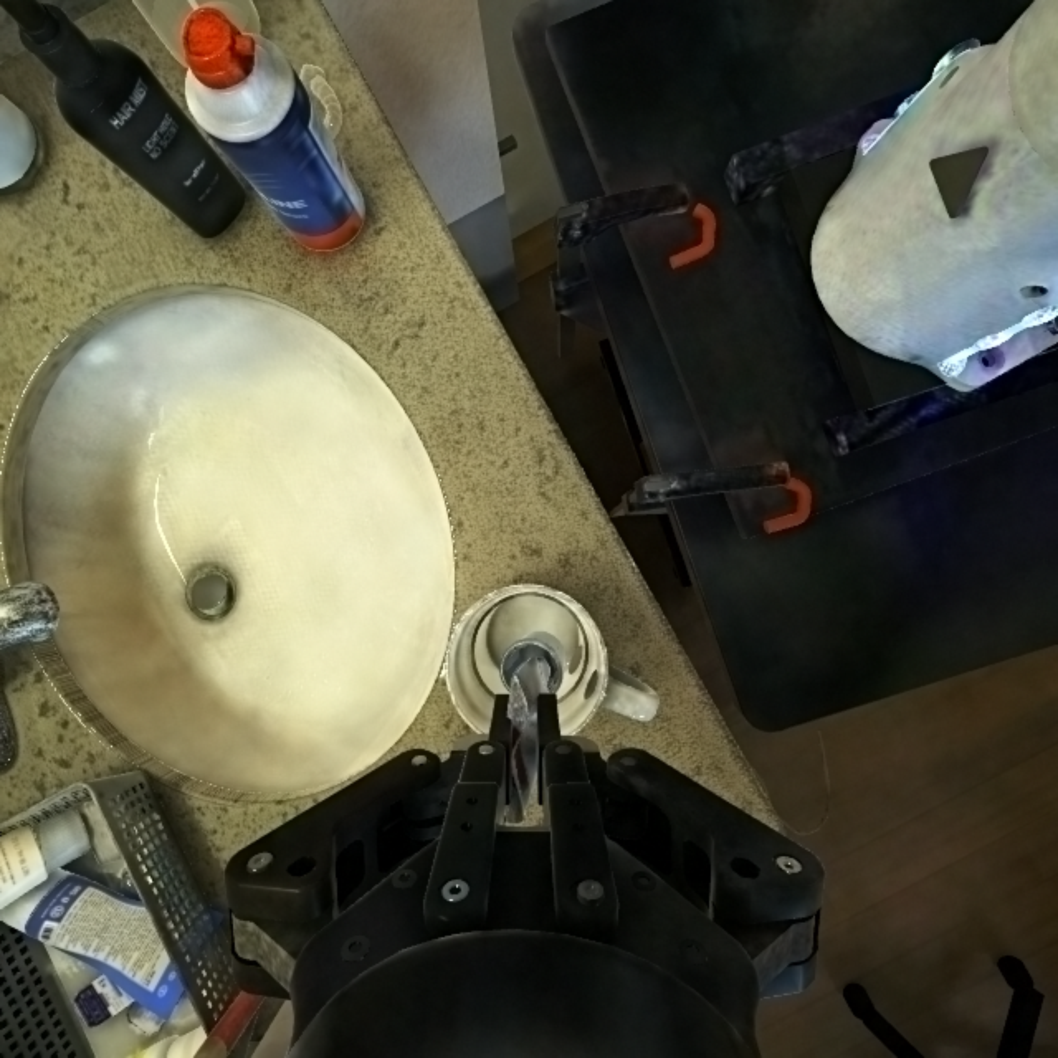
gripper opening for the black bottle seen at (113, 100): 6 cm
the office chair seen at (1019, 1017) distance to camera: 114 cm
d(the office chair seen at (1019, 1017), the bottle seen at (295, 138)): 189 cm
